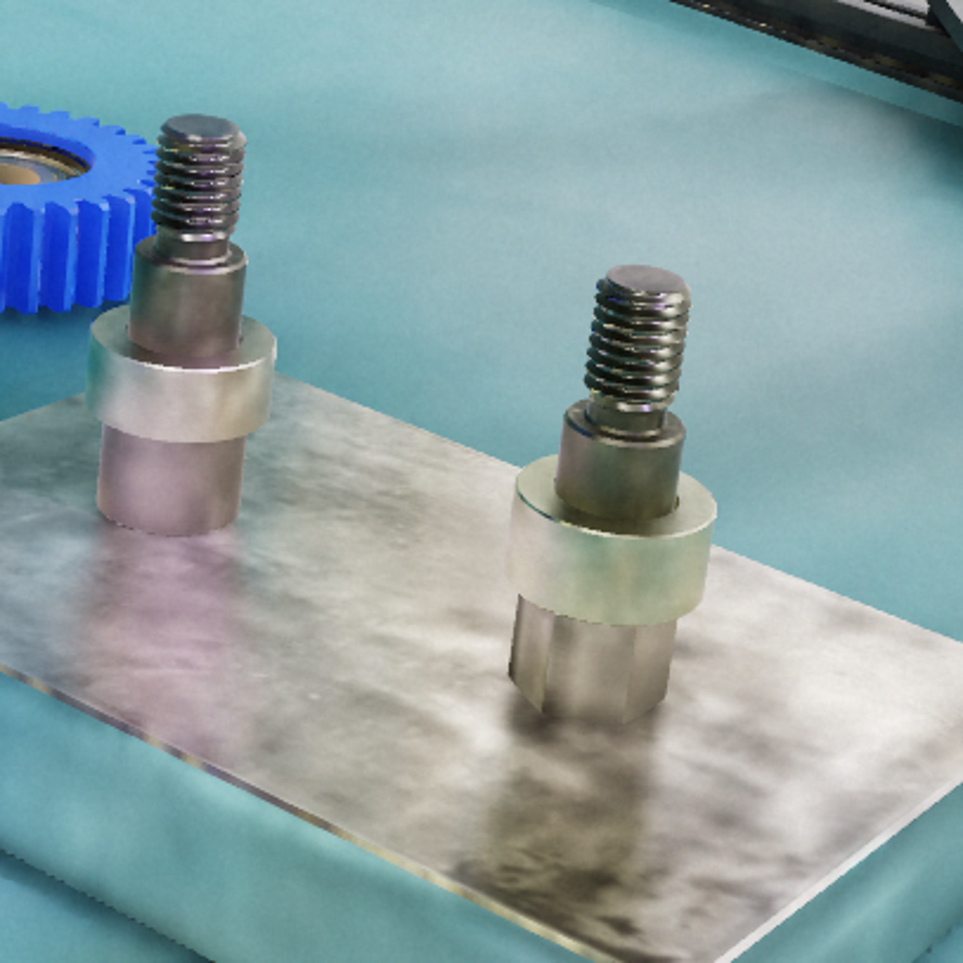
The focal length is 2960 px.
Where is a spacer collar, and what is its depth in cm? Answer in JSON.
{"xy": [216, 382], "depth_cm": 38.8}
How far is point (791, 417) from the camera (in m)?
0.535
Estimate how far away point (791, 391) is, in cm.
54.8
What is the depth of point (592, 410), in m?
0.356
